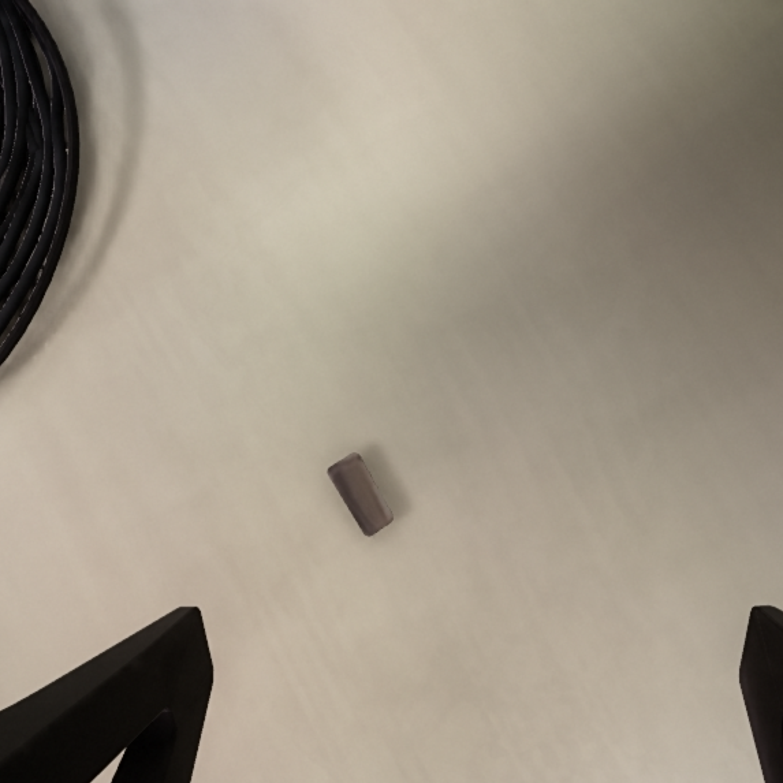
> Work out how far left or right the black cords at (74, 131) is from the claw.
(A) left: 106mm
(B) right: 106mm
A
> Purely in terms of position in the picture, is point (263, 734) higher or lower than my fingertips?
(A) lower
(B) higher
A
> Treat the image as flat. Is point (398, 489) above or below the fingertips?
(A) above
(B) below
A
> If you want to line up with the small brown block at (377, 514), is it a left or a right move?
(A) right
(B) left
B
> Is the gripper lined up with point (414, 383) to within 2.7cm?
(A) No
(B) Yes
B
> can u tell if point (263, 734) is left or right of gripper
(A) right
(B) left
B
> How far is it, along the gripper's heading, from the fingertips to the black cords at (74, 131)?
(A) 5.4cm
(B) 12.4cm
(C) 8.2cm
B
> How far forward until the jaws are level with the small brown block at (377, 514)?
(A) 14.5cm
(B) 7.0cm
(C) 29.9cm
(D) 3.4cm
B
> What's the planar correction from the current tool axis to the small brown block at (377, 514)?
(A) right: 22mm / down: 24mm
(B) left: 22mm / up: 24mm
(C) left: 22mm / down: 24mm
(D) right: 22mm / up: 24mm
C
